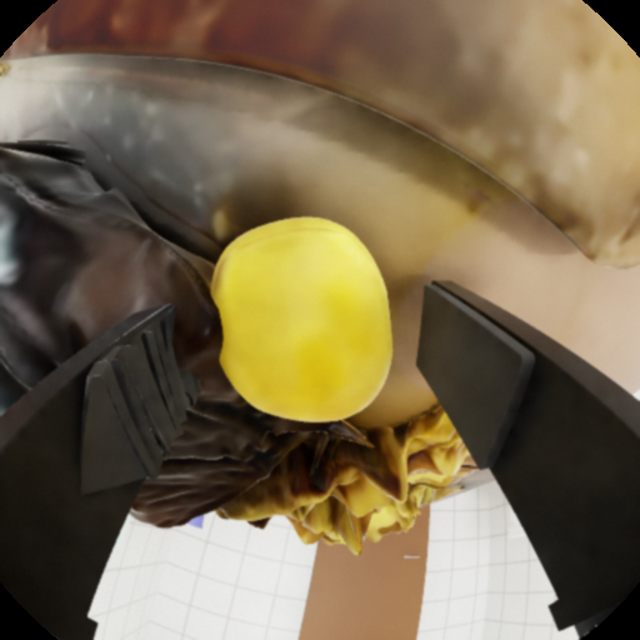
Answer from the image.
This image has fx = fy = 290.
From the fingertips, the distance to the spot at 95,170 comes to 10.8 cm.
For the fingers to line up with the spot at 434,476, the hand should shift 9.7 cm right.
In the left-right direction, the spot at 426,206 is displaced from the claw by 3.5 cm right.
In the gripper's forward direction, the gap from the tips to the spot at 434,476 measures 5.5 cm.
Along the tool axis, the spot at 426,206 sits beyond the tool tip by 0.6 cm.
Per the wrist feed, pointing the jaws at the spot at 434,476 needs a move down.
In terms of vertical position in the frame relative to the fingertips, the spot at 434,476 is further down.
